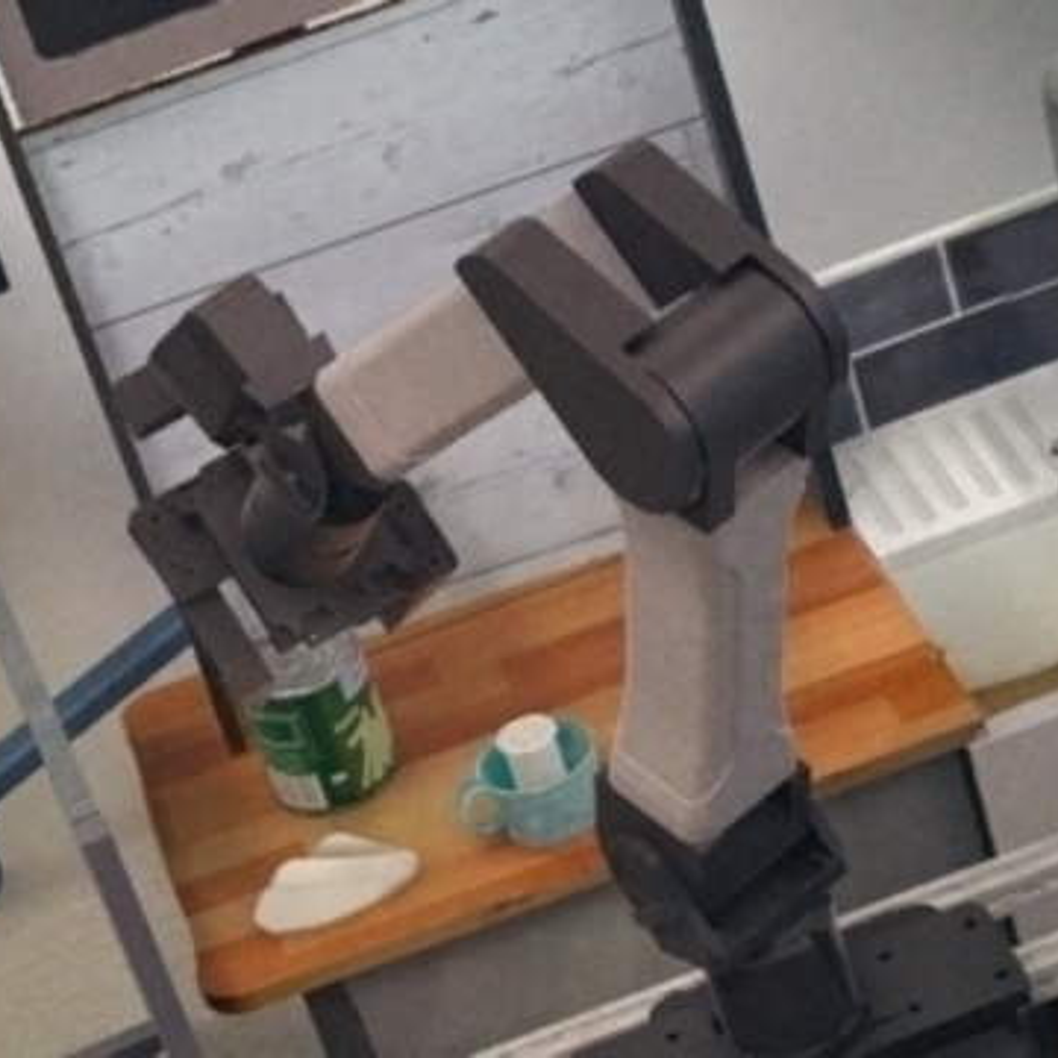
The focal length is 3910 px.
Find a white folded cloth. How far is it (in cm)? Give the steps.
Position in the image: (345, 859)
Edges: (256, 918), (396, 848)
Size in the image = sqrt((396 - 256)^2 + (918 - 848)^2) = 157 px
Physical size ≈ 7.7 cm
Depth = focal length * physical size / size in the image = 3910 * 7.7 / 157 = 191.8 cm
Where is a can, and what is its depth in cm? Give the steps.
Position in the image: (327, 733)
Edges: (259, 752), (381, 707)
Size in the image = sqrt((381 - 259)^2 + (752 - 707)^2) = 130 px
Physical size ≈ 6.5 cm
Depth = focal length * physical size / size in the image = 3910 * 6.5 / 130 = 195.5 cm
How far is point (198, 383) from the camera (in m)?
1.733
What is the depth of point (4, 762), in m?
2.909
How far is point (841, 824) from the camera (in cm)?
190.4
